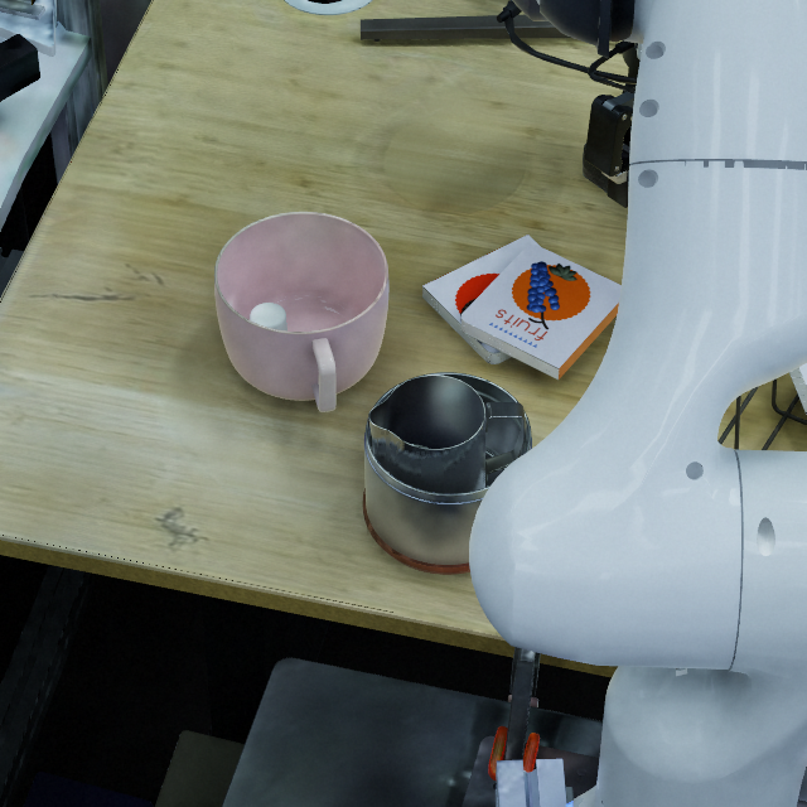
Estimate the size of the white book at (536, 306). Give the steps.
Real span ≈ 9.1 cm
Edges: (490, 284), (597, 336)
Apparent span = √((597 - 490)² + (336 - 284)²) = 119 px
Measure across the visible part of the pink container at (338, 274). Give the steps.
Real span ≈ 14.3 cm
Edges: (301, 211), (301, 400)
Apparent span = 400 - 211 = 189 px
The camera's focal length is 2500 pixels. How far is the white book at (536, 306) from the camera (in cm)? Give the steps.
Depth = focal length × real span / apparent span = 2500 × 9.1 / 119 = 191.2 cm
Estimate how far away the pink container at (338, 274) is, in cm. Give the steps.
Depth = focal length × real span / apparent span = 2500 × 14.3 / 189 = 189.2 cm
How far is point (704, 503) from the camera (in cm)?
119.1
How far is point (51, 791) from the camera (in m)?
2.321
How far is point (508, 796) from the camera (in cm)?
156.6
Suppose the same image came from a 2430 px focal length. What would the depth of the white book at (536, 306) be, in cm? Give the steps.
Depth = focal length × real span / apparent span = 2430 × 9.1 / 119 = 185.8 cm
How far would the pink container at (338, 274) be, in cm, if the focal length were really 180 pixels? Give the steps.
Depth = focal length × real span / apparent span = 180 × 14.3 / 189 = 13.6 cm
